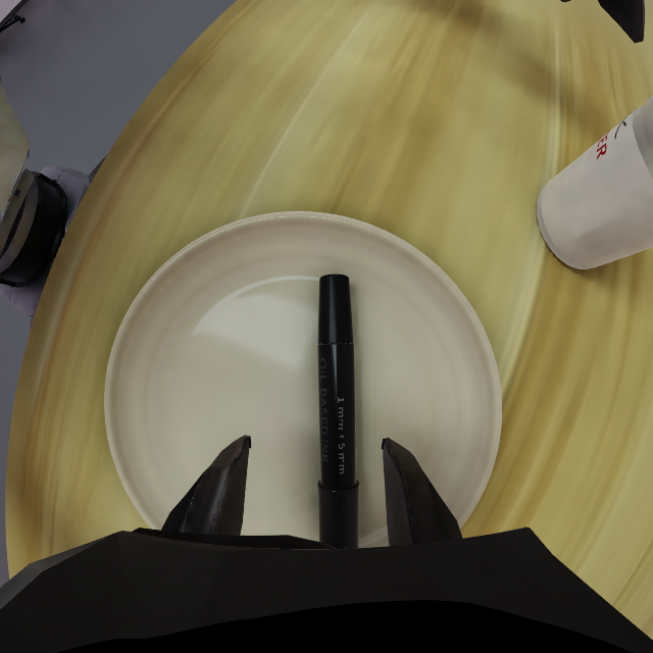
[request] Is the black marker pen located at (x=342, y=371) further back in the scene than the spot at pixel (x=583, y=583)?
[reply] yes
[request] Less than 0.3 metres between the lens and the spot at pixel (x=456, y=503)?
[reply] yes
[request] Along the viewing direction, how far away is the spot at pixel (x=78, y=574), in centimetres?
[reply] roughly 1.1 centimetres
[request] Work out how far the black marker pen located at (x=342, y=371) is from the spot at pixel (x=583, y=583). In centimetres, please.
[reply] roughly 13.2 centimetres
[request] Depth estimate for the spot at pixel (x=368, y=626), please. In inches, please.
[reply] roughly 0.6 inches
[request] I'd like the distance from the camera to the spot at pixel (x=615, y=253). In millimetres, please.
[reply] roughly 124 millimetres
